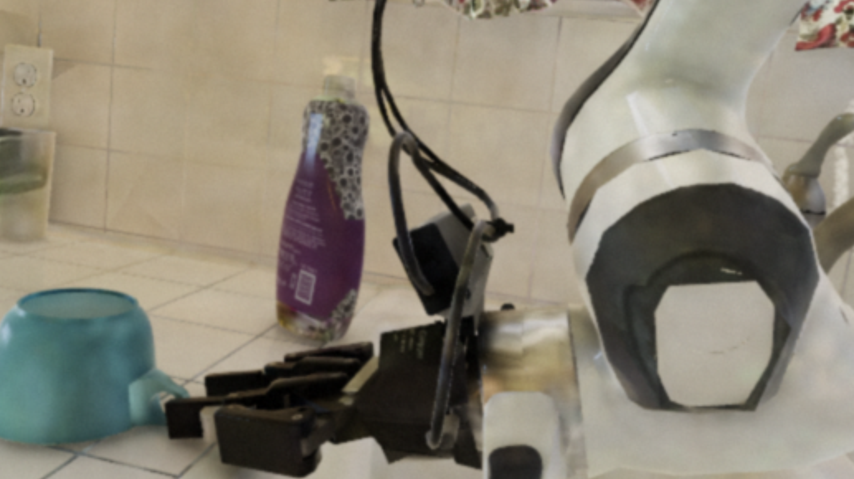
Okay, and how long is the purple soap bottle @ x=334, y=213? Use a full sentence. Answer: The longest side of the purple soap bottle @ x=334, y=213 is approximately 22.9 cm.
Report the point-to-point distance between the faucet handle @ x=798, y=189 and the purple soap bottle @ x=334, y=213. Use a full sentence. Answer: The distance separating the faucet handle @ x=798, y=189 and the purple soap bottle @ x=334, y=213 is roughly 44.8 cm.
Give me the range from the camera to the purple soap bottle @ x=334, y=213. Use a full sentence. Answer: In this image, the depth of the purple soap bottle @ x=334, y=213 is roughly 55.0 cm.
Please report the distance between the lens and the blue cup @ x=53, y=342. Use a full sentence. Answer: The blue cup @ x=53, y=342 lies at roughly 35.0 cm from the camera.
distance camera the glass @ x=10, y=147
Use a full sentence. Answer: From where the picture was taken, the glass @ x=10, y=147 is about 78.7 cm away.
